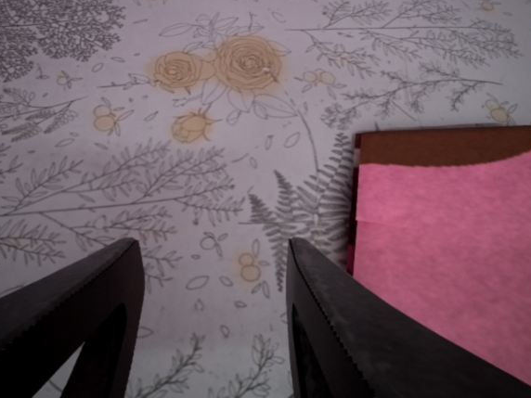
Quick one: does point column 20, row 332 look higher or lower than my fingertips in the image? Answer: lower
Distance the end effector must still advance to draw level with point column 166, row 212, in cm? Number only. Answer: 8.5
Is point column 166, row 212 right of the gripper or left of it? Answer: left
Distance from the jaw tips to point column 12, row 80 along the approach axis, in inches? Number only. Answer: 5.4
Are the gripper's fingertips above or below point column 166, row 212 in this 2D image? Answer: below
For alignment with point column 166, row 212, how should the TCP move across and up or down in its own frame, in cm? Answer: left by 3.2, down by 3.7
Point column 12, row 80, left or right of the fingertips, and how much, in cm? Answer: left by 12.0
